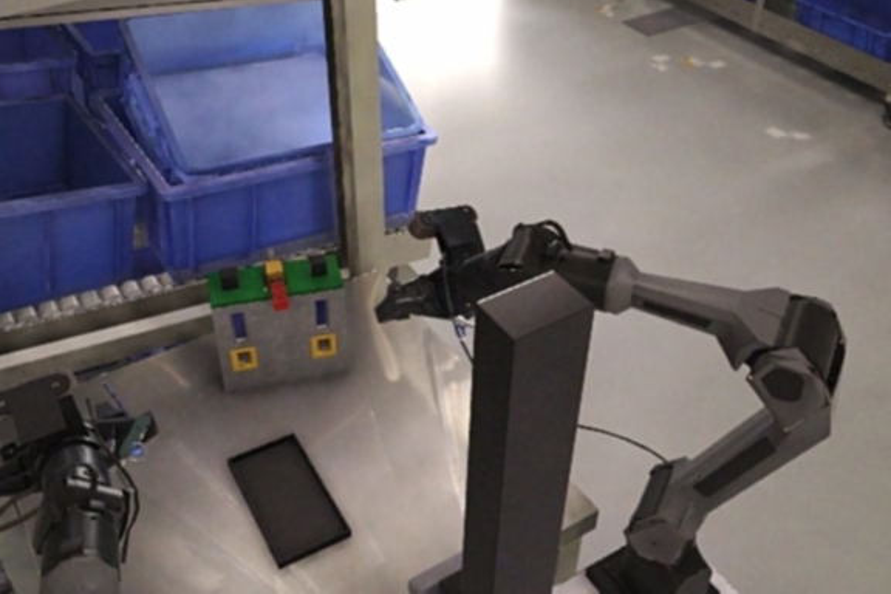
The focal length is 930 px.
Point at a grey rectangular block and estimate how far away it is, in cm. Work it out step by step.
Pixel: (307, 345)
Edges: (218, 351), (346, 332)
Size in the image = √((346 − 218)² + (351 − 332)²) = 129 px
True size ≈ 17.1 cm
Depth = focal length × true size / size in the image = 930 × 17.1 / 129 = 123.3 cm
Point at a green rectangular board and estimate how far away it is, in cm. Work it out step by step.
Pixel: (248, 279)
Edges: (208, 289), (264, 281)
Size in the image = √((264 − 208)² + (289 − 281)²) = 57 px
True size ≈ 7.2 cm
Depth = focal length × true size / size in the image = 930 × 7.2 / 57 = 117.5 cm
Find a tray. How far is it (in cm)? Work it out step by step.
Pixel: (308, 505)
Edges: (252, 516), (322, 481)
Size in the image = √((322 − 252)² + (516 − 481)²) = 78 px
True size ≈ 9.5 cm
Depth = focal length × true size / size in the image = 930 × 9.5 / 78 = 113.3 cm
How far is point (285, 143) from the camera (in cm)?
163.2
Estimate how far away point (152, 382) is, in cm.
130.0
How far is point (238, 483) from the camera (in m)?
1.144
